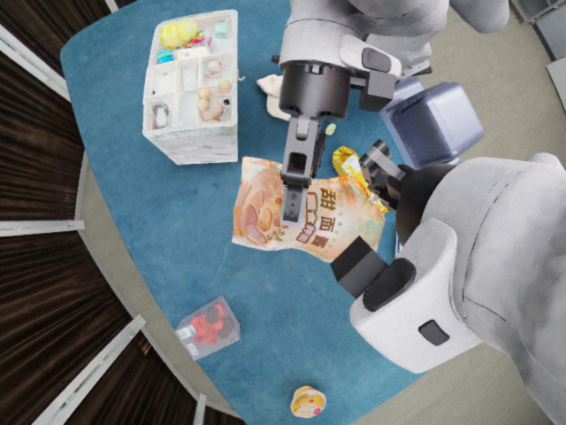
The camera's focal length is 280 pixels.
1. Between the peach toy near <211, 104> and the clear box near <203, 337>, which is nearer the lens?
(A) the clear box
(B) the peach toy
(B)
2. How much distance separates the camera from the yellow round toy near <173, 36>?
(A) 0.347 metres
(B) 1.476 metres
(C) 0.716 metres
(A)
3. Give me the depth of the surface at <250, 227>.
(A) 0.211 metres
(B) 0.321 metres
(B)
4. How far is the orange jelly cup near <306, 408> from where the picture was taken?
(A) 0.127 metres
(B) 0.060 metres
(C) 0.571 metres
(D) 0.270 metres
(C)
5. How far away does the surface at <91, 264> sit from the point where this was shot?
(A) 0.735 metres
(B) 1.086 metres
(B)
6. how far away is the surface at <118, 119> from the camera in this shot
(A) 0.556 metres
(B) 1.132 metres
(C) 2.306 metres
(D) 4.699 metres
(A)
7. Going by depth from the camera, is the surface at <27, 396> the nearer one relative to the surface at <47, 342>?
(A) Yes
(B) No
(A)
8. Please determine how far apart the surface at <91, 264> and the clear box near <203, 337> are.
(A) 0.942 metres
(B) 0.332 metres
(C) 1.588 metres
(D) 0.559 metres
(A)
